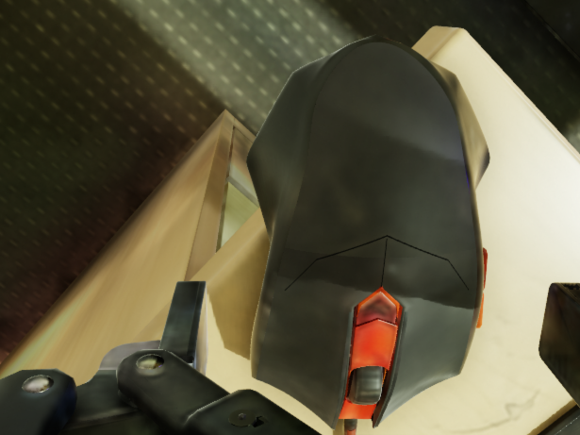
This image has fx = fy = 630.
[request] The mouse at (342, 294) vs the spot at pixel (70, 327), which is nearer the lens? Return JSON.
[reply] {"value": "mouse at (342, 294)"}
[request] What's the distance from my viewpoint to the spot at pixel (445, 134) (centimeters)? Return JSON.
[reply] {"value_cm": 16.1}
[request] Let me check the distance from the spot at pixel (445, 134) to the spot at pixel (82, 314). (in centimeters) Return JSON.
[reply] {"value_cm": 51.9}
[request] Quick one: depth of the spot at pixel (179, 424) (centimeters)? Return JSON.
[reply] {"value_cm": 9.6}
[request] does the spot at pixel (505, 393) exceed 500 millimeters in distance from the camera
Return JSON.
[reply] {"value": false}
